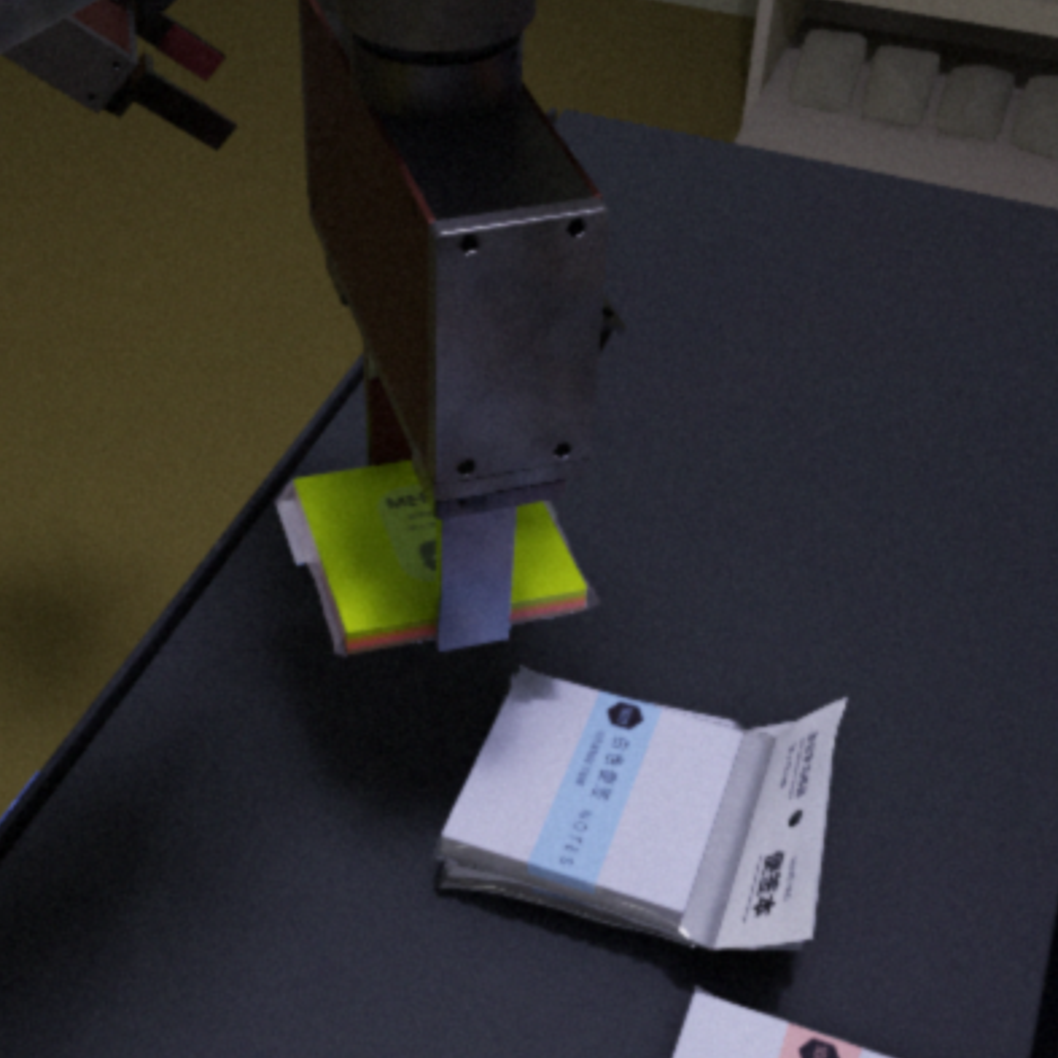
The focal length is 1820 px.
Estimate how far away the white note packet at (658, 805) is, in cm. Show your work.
True size: about 10.9 cm
Edge pixels: (468, 777), (818, 829)
Size in the image = sqrt((818 - 468)^2 + (829 - 777)^2) = 354 px
Depth = focal length * true size / size in the image = 1820 * 10.9 / 354 = 56.0 cm
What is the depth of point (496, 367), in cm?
45.6
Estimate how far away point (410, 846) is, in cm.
60.0
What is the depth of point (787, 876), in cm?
54.0
